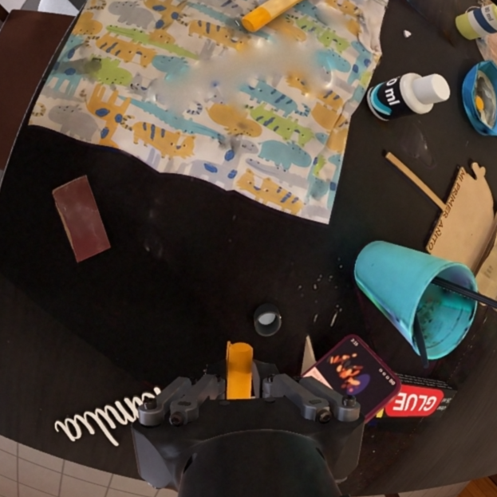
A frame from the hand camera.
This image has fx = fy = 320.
jaw tips to the wooden sign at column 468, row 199 forward along the gripper's axis:
6.7 centimeters
tip-to-dark grey hollow cylinder at column 268, row 324 offset:
Right 3.0 centimeters, up 1.6 centimeters and forward 6.3 centimeters
sideways alignment to the wooden sign:
Right 27.5 centimeters
